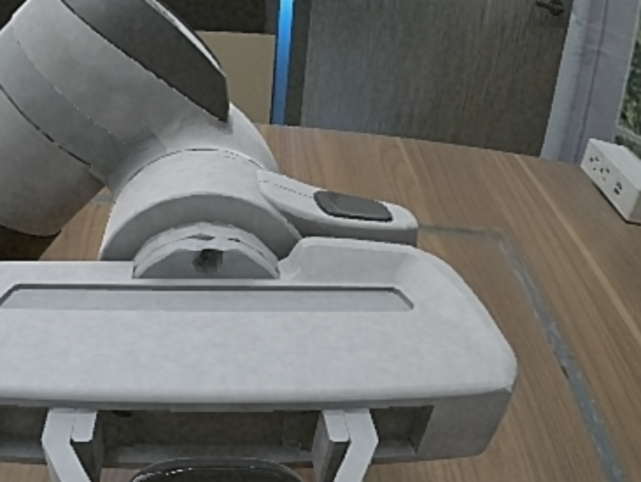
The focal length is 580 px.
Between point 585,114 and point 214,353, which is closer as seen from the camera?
point 214,353

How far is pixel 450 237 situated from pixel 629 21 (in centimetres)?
46.0

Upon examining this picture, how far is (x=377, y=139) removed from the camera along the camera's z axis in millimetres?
726

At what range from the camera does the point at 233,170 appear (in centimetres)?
22.6

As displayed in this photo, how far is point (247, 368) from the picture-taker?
160 millimetres

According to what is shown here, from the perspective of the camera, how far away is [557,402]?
0.388m

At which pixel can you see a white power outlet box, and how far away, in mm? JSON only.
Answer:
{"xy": [605, 172], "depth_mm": 696}

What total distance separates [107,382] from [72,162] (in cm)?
13.1

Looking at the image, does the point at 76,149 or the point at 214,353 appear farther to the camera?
the point at 76,149

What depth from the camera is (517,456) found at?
34.3cm

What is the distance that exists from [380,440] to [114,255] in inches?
4.61

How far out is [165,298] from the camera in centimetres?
19.0

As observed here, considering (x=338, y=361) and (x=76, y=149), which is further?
(x=76, y=149)

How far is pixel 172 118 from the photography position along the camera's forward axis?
0.806 feet

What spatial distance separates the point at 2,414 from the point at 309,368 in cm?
9.4

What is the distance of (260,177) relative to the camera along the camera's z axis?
0.747 ft

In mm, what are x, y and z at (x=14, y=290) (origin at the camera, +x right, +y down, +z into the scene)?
(-106, 17, 181)

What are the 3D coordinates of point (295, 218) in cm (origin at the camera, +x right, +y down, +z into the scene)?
(-0.9, -0.8, 21.7)
